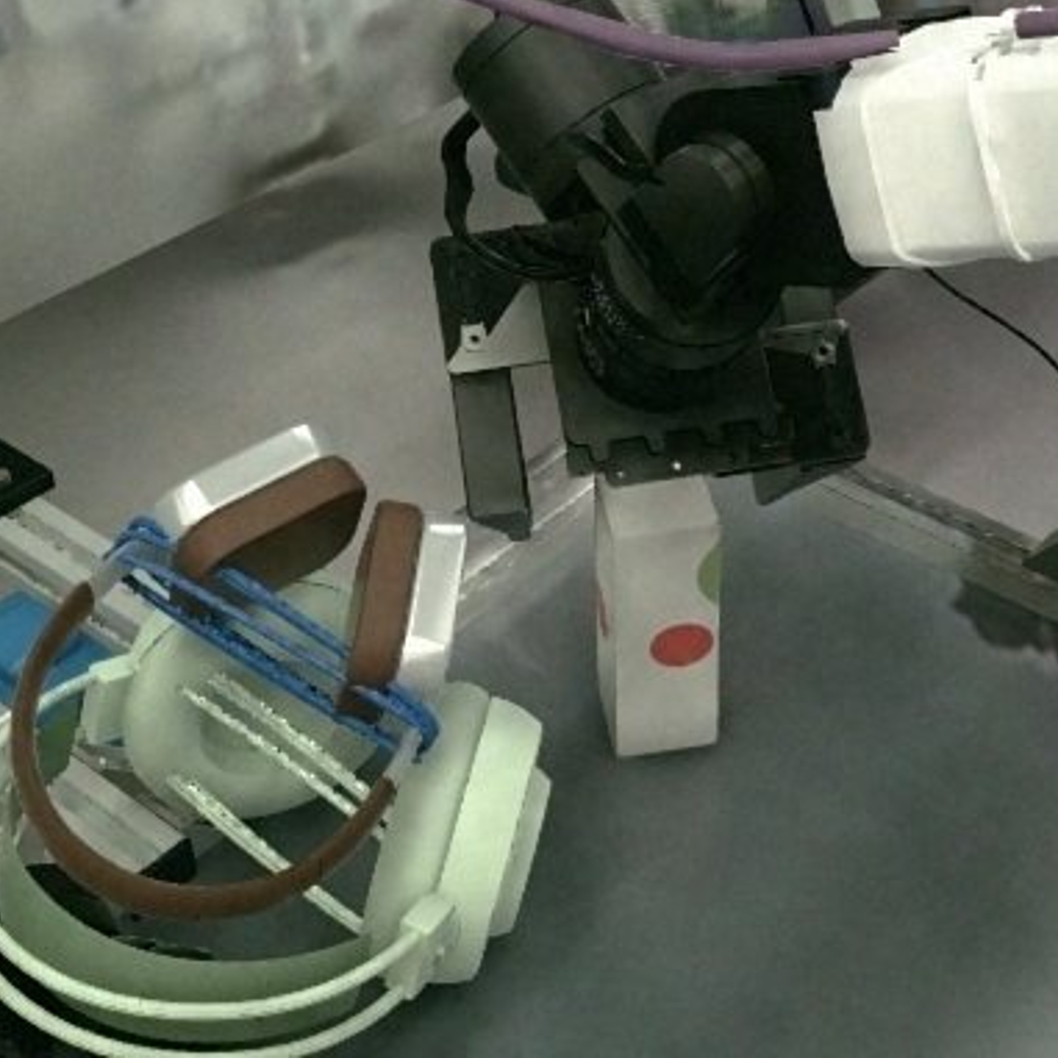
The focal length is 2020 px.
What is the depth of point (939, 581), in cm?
94.0
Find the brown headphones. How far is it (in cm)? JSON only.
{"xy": [304, 481], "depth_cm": 69.2}
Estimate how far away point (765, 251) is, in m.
0.55
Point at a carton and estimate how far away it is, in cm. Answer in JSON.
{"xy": [673, 553], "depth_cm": 78.9}
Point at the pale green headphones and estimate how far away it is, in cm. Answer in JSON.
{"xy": [454, 906], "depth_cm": 68.4}
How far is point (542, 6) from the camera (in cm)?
51.3
